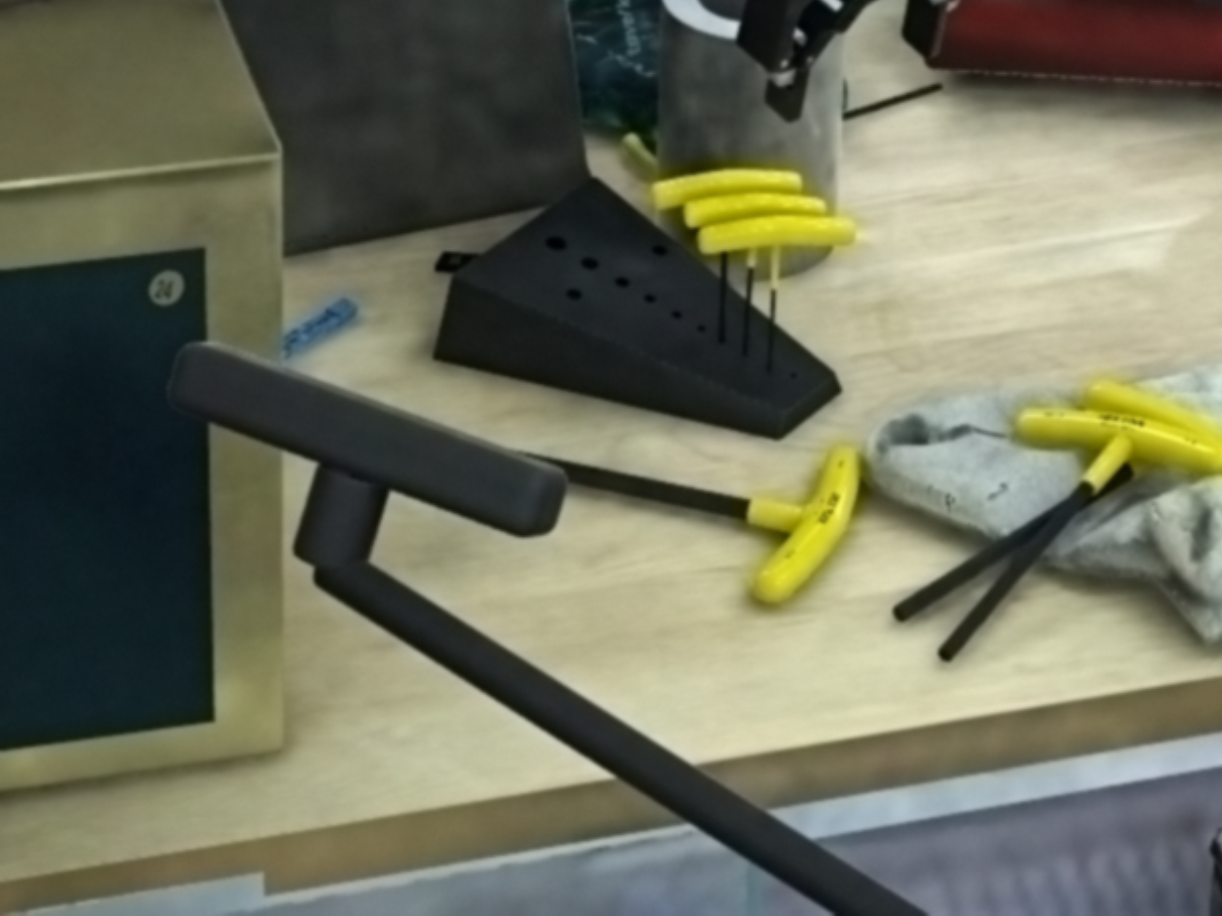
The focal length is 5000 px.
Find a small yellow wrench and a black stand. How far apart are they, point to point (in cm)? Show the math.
Small yellow wrench: at (774, 180), depth ~ 258.6 cm
Black stand: at (649, 349), depth ~ 261.8 cm
Offset across the image ~ 11.0 cm
Depth offset = 261.8 - 258.6 = 3.2 cm
Straight-line distance = sqrt(offset across the image**2 + depth offset**2) = sqrt(11.0**2 + 3.2**2) = 11.5 cm
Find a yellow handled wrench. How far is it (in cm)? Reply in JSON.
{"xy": [1035, 425], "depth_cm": 255.7}
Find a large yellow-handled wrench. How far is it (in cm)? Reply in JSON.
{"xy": [822, 530], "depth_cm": 250.0}
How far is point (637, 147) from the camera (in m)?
2.83
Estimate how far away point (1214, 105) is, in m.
2.91
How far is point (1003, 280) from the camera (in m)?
2.74
